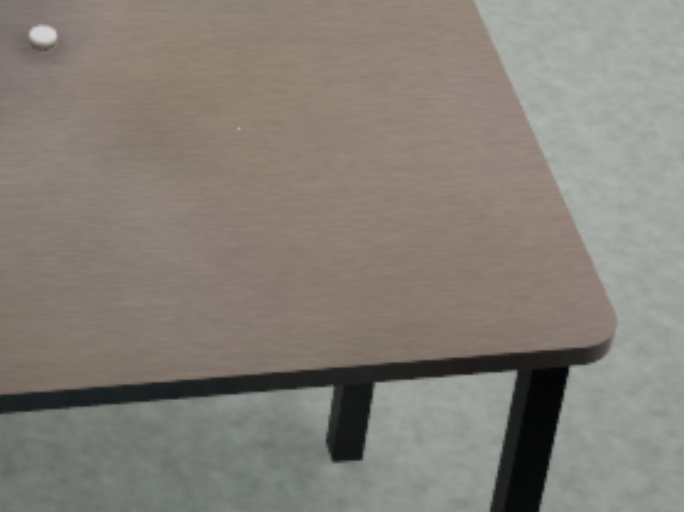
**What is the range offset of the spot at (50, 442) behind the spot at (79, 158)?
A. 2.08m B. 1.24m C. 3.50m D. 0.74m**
D.

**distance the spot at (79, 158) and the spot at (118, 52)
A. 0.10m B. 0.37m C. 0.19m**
C.

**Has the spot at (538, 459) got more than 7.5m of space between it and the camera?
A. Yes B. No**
B.

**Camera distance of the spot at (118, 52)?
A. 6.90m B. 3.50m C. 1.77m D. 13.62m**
B.

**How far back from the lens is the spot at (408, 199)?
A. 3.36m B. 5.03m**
A.

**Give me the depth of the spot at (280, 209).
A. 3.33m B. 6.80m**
A.

